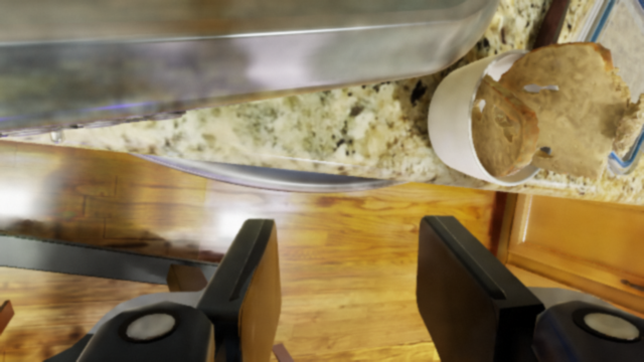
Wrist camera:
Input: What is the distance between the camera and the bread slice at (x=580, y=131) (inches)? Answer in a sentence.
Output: In camera coordinates, the bread slice at (x=580, y=131) has a depth of 11.5 in.
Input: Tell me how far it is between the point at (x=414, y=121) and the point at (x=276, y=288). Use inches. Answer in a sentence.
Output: The point at (x=276, y=288) lies at a distance from the point at (x=414, y=121) of about 11.2 in.
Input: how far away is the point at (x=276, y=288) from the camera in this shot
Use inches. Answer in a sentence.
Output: From where the picture was taken, the point at (x=276, y=288) is about 3.2 in away.
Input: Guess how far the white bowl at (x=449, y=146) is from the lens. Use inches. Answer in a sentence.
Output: From the lens, the white bowl at (x=449, y=146) is about 12.6 in away.
